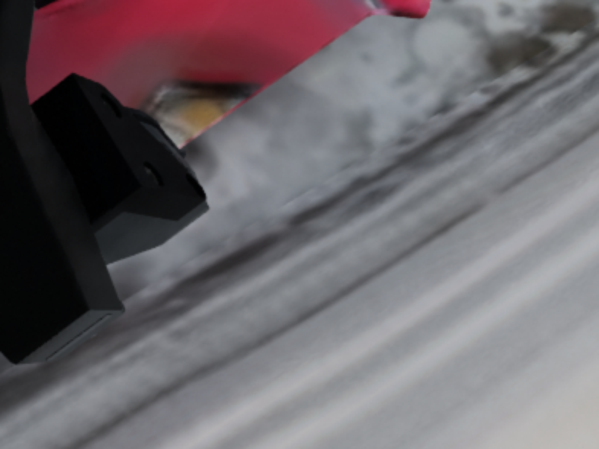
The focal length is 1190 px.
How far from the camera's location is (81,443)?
0.298 metres

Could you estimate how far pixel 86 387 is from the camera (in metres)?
0.302

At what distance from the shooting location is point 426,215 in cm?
33.5

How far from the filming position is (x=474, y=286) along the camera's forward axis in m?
0.315

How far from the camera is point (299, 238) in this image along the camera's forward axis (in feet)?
1.069

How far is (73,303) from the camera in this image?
182 mm

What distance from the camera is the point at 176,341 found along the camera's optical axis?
12.22 inches

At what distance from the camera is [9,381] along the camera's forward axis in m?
0.309

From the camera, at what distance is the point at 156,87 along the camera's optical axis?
0.992 feet

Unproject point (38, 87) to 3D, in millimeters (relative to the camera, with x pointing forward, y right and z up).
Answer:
(295, -65, 34)
